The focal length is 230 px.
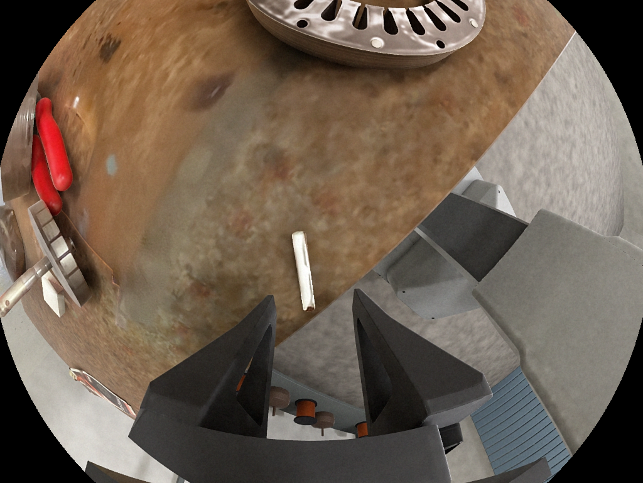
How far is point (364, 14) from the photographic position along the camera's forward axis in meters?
0.069

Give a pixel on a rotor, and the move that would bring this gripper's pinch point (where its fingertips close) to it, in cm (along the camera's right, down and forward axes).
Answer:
(73,278), offset (-18.7, -0.2, -1.4)

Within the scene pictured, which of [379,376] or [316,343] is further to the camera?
[316,343]

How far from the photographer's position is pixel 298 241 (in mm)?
121

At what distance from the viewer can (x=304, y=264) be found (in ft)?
0.414

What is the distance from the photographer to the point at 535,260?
0.182 meters

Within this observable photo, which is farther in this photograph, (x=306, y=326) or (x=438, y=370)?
(x=306, y=326)

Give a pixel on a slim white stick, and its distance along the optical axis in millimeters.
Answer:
(304, 282), 130 millimeters

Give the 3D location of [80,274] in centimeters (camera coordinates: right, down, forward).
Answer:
(-19.0, 2.6, 10.5)

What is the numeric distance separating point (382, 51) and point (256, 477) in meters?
0.142

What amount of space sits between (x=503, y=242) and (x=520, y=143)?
1061mm

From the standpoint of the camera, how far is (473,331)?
4.040ft

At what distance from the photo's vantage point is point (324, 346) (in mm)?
1211

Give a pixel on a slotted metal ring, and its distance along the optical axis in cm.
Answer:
(380, 48), 7.2 cm

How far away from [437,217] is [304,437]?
170.3 centimetres

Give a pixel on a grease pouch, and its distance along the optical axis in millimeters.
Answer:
[124, 406], 251 millimeters

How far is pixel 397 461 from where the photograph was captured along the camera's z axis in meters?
0.027

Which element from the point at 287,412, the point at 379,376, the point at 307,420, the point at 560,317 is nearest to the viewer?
the point at 379,376

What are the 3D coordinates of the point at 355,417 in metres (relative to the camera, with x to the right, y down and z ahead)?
(0.253, 1.326, 1.343)

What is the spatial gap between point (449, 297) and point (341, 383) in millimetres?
1165

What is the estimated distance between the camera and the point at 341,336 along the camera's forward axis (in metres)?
1.182
